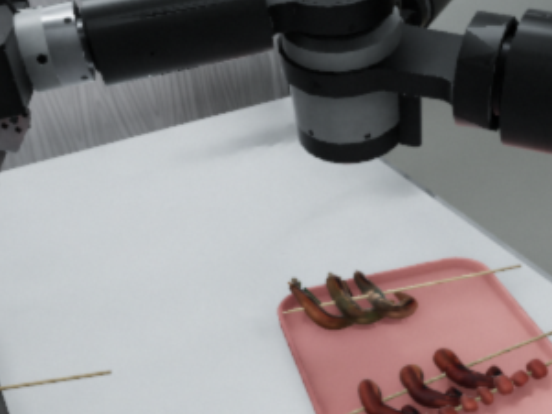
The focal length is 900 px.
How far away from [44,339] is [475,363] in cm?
41.2

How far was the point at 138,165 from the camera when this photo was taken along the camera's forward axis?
4.016 feet

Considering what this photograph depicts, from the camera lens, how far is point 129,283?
0.96m

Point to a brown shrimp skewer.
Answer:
(320,315)

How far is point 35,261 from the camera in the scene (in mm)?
1029

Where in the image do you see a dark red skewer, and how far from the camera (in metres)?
[442,359], 0.747 metres

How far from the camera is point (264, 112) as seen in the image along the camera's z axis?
4.403 feet

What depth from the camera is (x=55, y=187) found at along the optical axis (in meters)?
1.19

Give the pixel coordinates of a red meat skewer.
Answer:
[536, 367]

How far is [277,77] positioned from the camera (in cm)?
142.0

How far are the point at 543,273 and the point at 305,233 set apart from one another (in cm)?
26.6

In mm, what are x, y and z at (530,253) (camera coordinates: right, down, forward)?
(656, 121, 2269)

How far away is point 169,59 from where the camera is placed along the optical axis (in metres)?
0.46

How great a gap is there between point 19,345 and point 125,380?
0.13 metres

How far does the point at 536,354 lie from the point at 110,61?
1.585 ft

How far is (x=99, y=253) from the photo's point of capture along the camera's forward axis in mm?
1026

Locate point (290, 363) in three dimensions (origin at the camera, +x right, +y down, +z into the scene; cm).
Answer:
(1.4, 13.9, 80.7)
